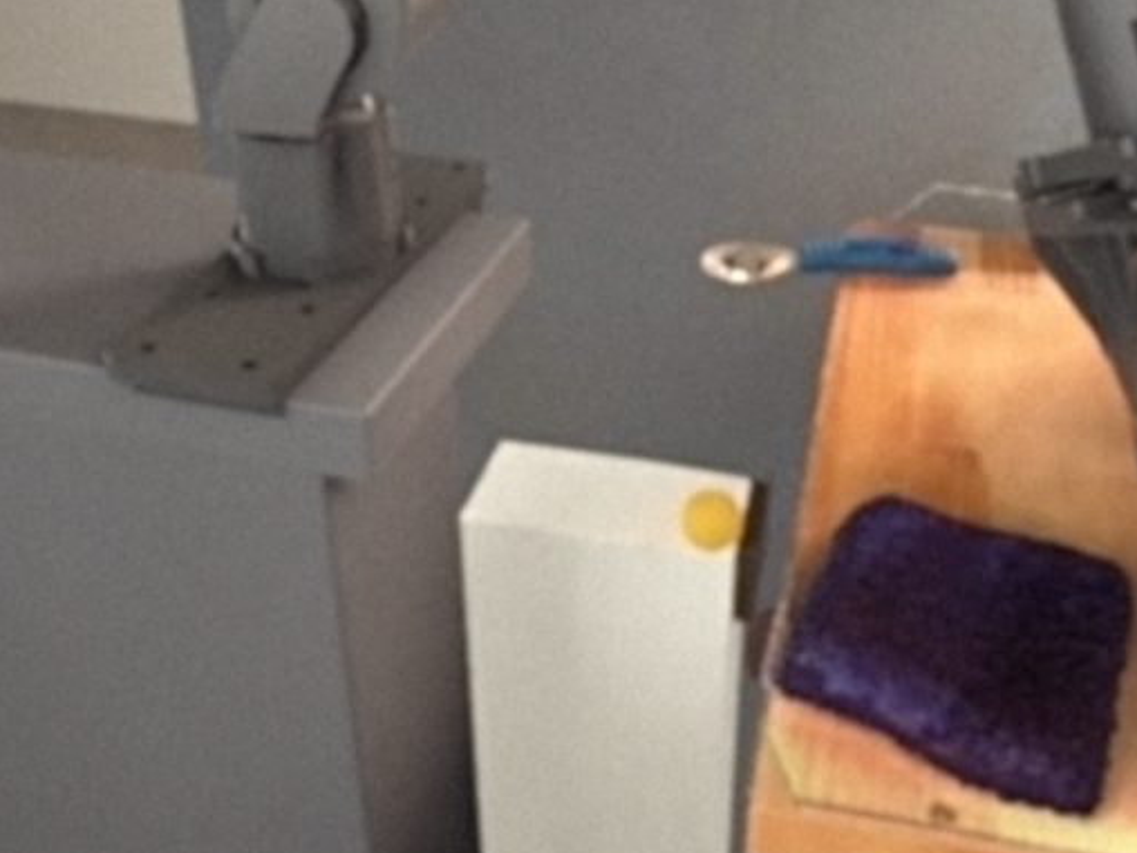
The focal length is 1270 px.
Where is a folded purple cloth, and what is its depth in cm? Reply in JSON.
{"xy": [983, 612], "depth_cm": 42.7}
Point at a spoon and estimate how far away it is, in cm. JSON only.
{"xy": [867, 249], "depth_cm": 65.4}
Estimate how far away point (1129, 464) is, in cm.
52.3
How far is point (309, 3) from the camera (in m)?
0.430
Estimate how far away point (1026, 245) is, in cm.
70.3
